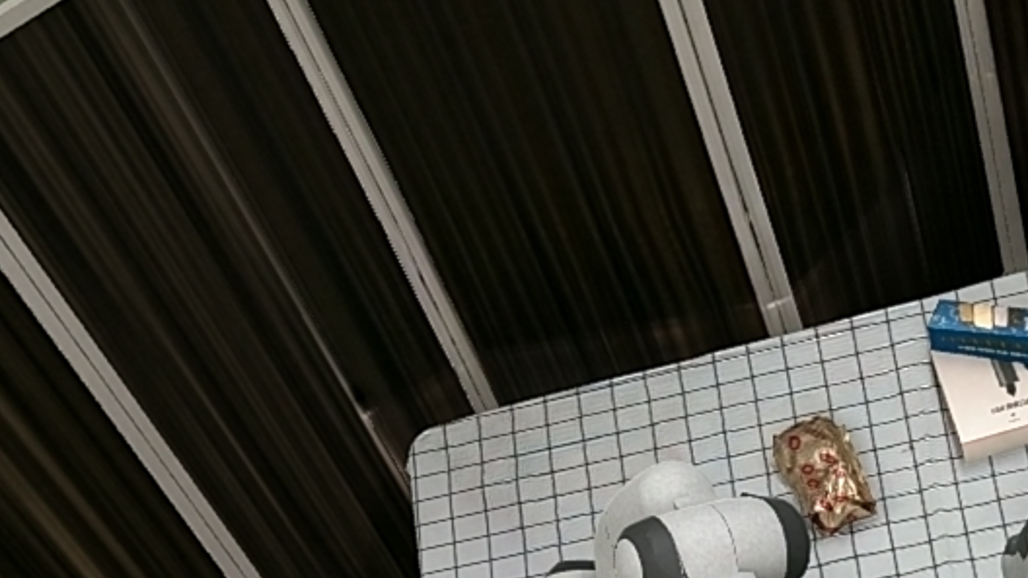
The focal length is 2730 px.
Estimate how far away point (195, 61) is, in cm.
325.6
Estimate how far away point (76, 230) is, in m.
3.362
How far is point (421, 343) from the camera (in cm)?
384.7
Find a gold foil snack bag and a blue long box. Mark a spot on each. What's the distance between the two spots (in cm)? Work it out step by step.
Gold foil snack bag: pixel (836, 491), depth ≈ 354.2 cm
Blue long box: pixel (1003, 341), depth ≈ 353.0 cm
Difference in the image plane ≈ 28.9 cm
Depth difference = 354.2 - 353.0 = 1.2 cm
Straight-line distance = sqrt(difference in the image plane^2 + depth difference^2) = sqrt(28.9^2 + 1.2^2) = 28.9 cm
